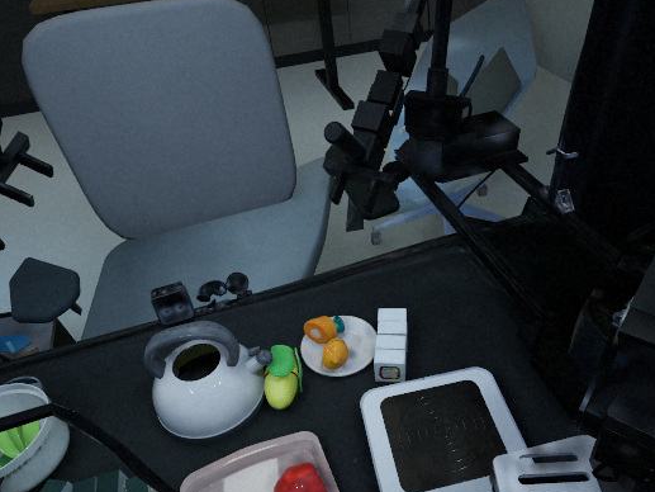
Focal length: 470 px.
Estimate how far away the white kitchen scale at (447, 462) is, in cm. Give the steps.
True size ~ 15.3 cm
Opposite edges: (377, 479), (525, 445)
Apparent size = sqrt((525 - 377)**2 + (479 - 445)**2) = 152 px
Depth = focal length * true size / apparent size = 470 * 15.3 / 152 = 47.3 cm
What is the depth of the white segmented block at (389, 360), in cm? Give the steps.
True size ~ 4.2 cm
Opposite edges: (389, 348), (389, 381)
Apparent size = 381 - 348 = 33 px
Depth = focal length * true size / apparent size = 470 * 4.2 / 33 = 59.8 cm
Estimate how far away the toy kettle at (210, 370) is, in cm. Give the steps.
True size ~ 13.6 cm
Opposite edges: (199, 320), (225, 437)
Apparent size = sqrt((225 - 199)**2 + (437 - 320)**2) = 120 px
Depth = focal length * true size / apparent size = 470 * 13.6 / 120 = 53.3 cm
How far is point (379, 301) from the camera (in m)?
0.676
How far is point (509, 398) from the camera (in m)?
0.556
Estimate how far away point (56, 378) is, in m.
0.604
